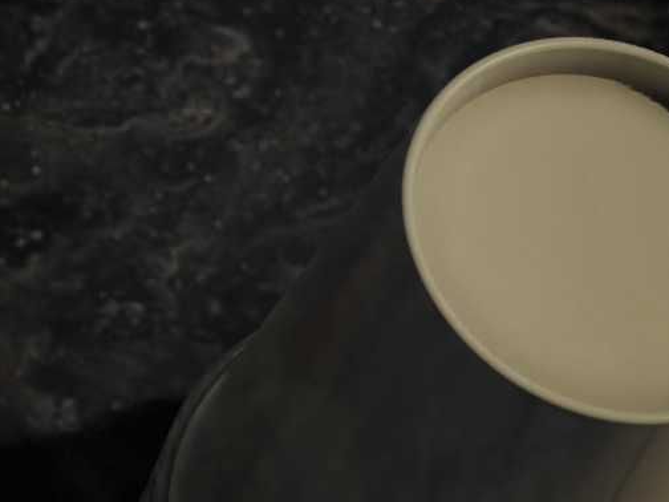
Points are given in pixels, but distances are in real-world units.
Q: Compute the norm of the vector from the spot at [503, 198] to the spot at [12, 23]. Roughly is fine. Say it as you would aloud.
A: nineteen centimetres
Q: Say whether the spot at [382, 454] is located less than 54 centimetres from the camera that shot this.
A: yep
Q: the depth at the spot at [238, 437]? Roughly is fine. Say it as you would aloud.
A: forty-one centimetres
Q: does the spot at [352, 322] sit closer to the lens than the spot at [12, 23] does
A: yep
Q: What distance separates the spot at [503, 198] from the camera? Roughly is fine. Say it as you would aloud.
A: thirty-seven centimetres
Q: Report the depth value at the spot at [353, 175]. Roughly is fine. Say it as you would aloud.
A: fifty-three centimetres
